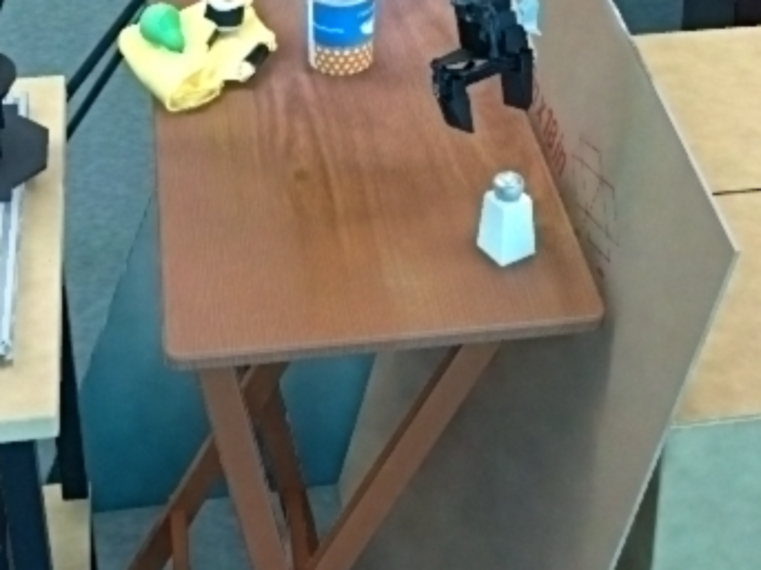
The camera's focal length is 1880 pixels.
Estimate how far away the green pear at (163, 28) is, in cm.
179.0
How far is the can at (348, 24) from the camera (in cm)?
179.2
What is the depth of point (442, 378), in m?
1.59
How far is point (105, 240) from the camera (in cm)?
272.3
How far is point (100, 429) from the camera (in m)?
2.23
